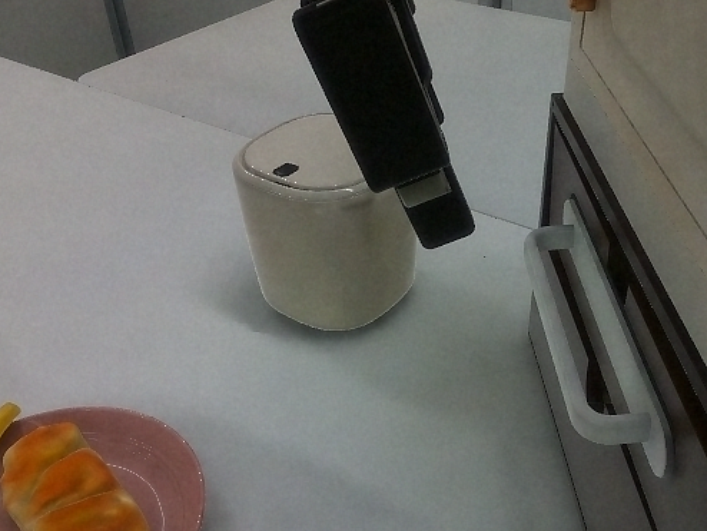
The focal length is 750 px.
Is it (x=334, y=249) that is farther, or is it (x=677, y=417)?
(x=334, y=249)

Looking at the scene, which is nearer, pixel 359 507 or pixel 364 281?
pixel 359 507

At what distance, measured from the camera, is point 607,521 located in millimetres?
401

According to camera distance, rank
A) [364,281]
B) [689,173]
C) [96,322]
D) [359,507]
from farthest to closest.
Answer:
[96,322] > [364,281] > [359,507] > [689,173]

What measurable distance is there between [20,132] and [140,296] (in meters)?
0.423

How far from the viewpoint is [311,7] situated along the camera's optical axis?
22.0 centimetres

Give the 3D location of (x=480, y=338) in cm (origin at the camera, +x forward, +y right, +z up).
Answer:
(61.7, 10.6, -6.1)

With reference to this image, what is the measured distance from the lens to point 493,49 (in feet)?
3.815

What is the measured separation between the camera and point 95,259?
75.3cm

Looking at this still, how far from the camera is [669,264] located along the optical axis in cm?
30.8

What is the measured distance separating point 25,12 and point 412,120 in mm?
1784

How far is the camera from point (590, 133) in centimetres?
42.1

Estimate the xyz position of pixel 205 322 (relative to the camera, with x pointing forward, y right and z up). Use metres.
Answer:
(0.661, -0.126, -0.050)

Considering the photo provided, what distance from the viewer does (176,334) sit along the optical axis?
0.651 meters

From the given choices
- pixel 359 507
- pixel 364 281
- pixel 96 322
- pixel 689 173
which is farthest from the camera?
pixel 96 322

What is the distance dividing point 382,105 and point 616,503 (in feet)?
0.879

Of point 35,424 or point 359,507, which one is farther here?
point 35,424

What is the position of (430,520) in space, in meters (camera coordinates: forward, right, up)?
(0.475, 0.050, -0.165)

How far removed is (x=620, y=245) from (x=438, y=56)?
32.54 inches

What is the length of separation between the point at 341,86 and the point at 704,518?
8.05 inches

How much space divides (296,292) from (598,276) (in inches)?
11.13

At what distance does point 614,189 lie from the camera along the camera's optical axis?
0.380m

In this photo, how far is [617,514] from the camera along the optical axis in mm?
382
